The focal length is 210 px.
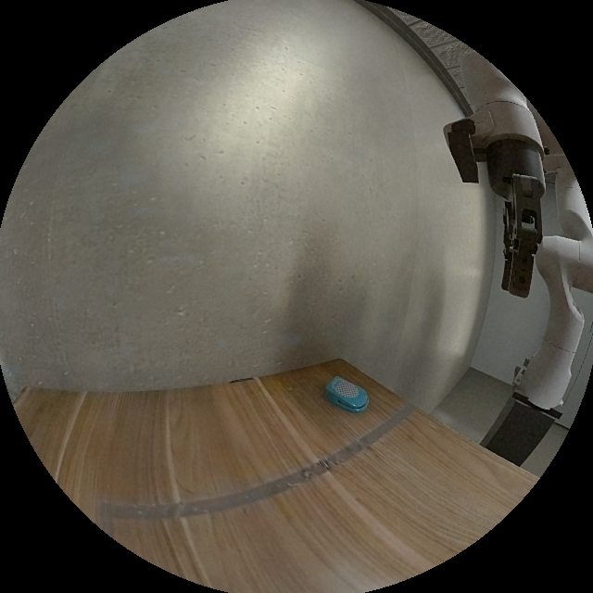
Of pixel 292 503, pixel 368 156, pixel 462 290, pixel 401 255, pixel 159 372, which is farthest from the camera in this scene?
pixel 462 290

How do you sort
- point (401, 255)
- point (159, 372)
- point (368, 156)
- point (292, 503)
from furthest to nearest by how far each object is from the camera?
1. point (401, 255)
2. point (368, 156)
3. point (159, 372)
4. point (292, 503)

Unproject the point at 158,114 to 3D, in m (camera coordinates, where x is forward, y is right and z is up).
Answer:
(0.186, -0.215, 0.284)

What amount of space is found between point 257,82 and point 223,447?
1.963 feet

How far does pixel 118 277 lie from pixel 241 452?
295 millimetres

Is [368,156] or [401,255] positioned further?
[401,255]

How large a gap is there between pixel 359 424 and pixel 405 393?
0.70m

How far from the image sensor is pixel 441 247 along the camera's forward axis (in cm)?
68.0

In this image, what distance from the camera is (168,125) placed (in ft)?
0.66

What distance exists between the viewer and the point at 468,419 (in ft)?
3.66

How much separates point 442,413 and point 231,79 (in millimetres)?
2172

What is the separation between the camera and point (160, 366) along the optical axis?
0.930 ft

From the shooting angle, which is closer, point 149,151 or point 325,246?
point 149,151

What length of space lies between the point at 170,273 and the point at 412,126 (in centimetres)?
83.4

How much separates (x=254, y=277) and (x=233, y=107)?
0.31m

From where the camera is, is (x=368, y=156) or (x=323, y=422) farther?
(x=368, y=156)

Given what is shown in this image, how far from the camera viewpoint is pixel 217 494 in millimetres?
141

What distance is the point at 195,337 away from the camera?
0.31 m

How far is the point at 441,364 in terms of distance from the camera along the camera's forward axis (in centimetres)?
102.1

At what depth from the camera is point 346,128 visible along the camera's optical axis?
357 millimetres

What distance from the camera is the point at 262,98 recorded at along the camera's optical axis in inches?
10.15

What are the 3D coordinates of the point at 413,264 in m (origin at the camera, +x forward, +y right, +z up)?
(0.579, 0.366, 0.100)

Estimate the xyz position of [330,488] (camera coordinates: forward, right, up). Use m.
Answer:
(0.164, 0.038, -0.218)
